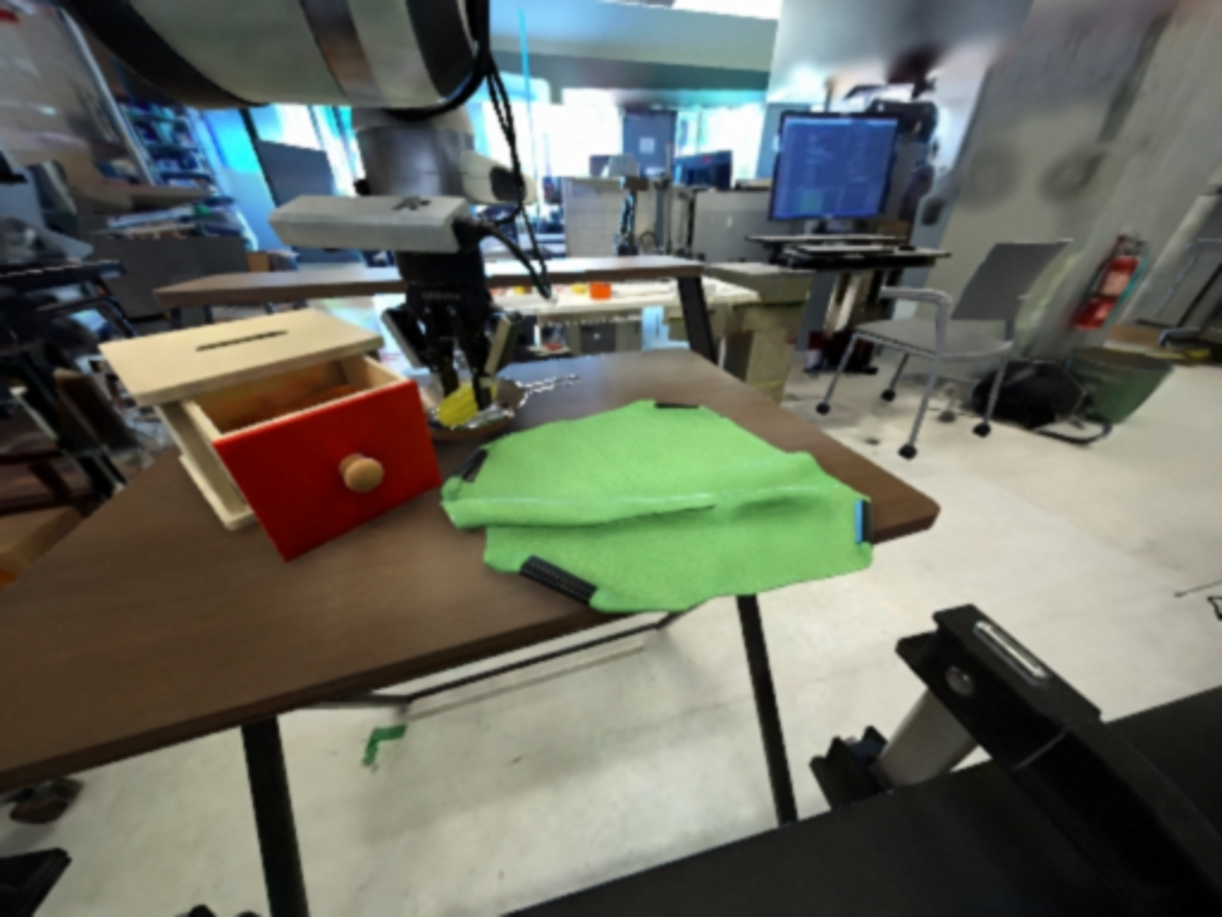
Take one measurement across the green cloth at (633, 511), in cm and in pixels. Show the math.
Real size ≈ 27.8 cm
Endpoints: (486, 545), (820, 469)
Apparent size = √((820 - 486)² + (545 - 469)²) = 343 px
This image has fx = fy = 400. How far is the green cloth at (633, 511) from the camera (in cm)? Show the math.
Depth = focal length × real size / apparent size = 400 × 27.8 / 343 = 32.4 cm
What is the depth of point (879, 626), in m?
1.02
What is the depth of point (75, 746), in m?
0.18
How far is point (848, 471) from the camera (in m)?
0.35
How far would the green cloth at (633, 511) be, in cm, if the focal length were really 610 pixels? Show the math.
Depth = focal length × real size / apparent size = 610 × 27.8 / 343 = 49.4 cm
